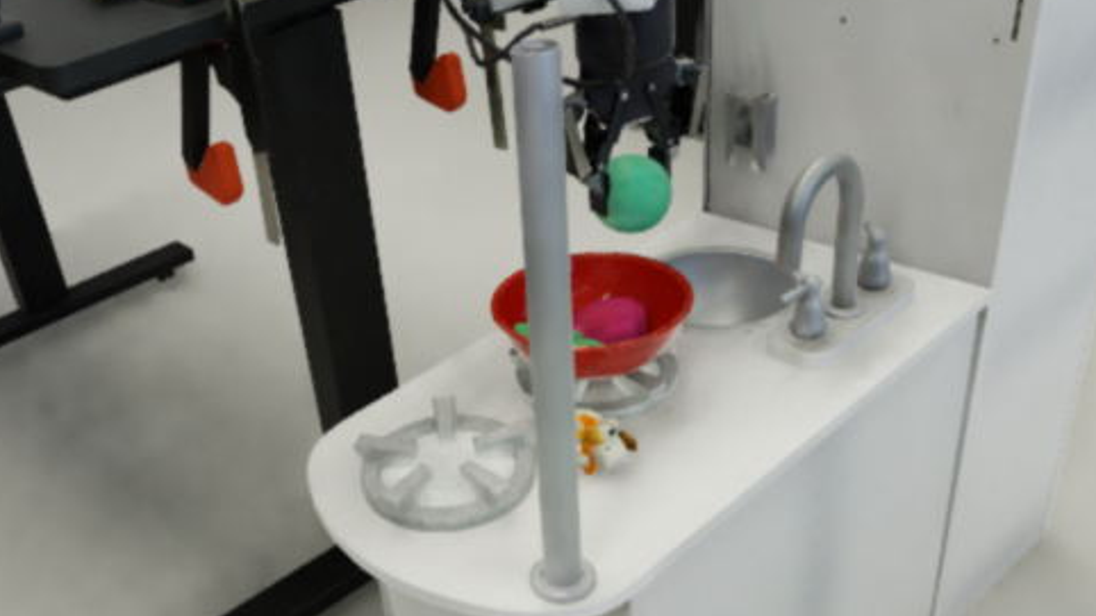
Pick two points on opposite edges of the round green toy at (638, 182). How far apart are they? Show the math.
True size ~ 6.4 cm
Edge pixels: (628, 233), (645, 154)
Size in pixels = sqrt((645 - 628)**2 + (233 - 154)**2) = 81 px
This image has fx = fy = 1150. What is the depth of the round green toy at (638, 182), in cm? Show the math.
Distance from the camera = focal length * true size / size in pixels = 1150 * 6.4 / 81 = 90.9 cm
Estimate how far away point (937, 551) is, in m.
1.152
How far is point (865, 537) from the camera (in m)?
1.009
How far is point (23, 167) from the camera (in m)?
1.981
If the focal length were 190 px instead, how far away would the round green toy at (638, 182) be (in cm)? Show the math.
Distance from the camera = focal length * true size / size in pixels = 190 * 6.4 / 81 = 15.0 cm
